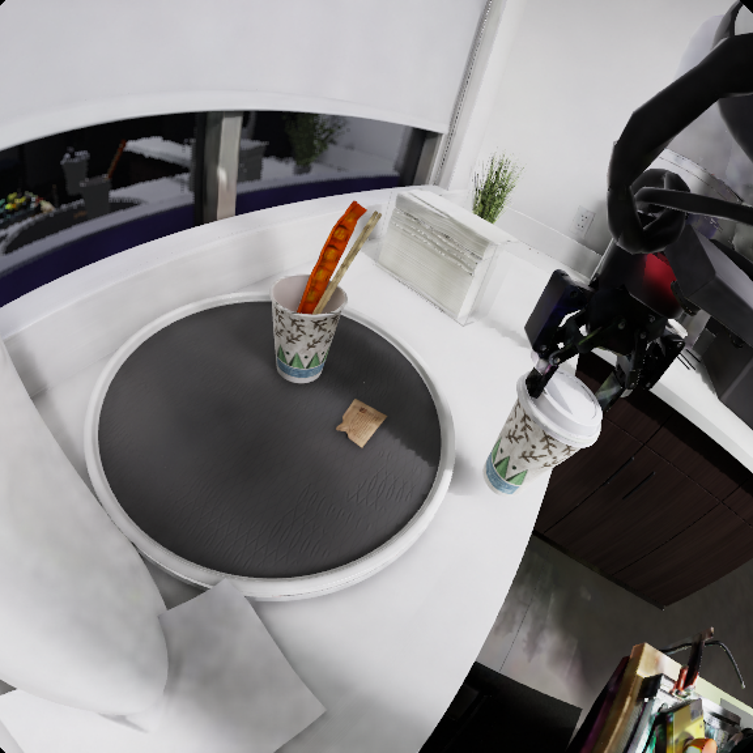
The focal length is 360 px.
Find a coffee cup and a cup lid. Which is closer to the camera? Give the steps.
Coffee cup: at (307, 334), depth ≈ 38.2 cm
Cup lid: at (578, 421), depth ≈ 25.9 cm
Comparison: 25.9 < 38.2
Closer: cup lid
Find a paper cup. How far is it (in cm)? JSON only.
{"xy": [519, 455], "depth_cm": 30.3}
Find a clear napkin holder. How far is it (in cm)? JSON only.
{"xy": [490, 269], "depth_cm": 60.0}
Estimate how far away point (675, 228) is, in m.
0.086
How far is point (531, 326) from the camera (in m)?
0.251
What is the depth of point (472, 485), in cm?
41.1
